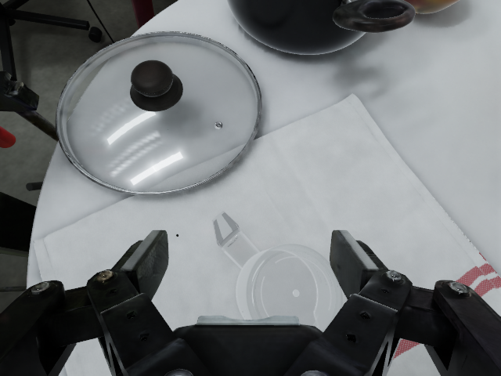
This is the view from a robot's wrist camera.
The straight-line distance between the gripper tips and the glass pot lid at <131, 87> is 249 millimetres.
Point <376, 253> sits 190 millimetres from the gripper's fingertips.
I can touch point <468, 244> with my fingertips by moving 236 millimetres right, 71 millimetres down and 116 millimetres forward.
